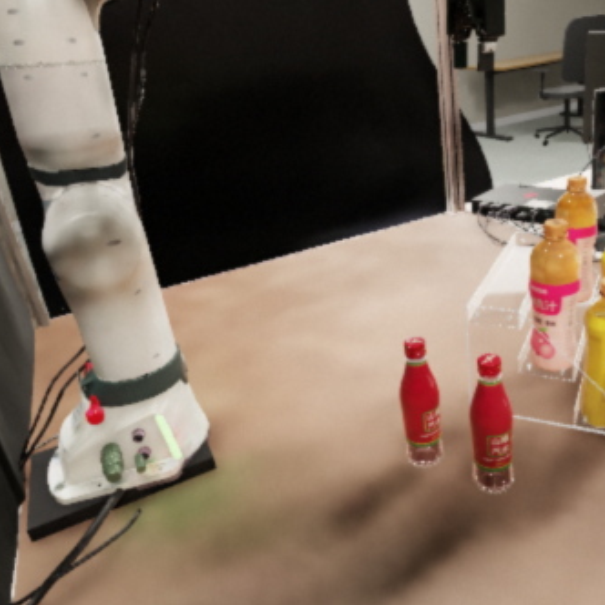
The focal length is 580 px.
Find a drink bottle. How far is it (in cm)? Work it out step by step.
Position in the image: (551, 299)
Edge pixels: (554, 236), (554, 344)
Apparent size = 344 - 236 = 108 px
Real size: about 15.0 cm
Distance from the camera = focal length * real size / apparent size = 580 * 15.0 / 108 = 80.6 cm
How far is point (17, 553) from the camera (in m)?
0.73
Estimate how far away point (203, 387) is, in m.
1.03
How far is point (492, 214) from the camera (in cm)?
164.9
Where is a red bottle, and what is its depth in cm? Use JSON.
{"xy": [500, 418], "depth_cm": 68.1}
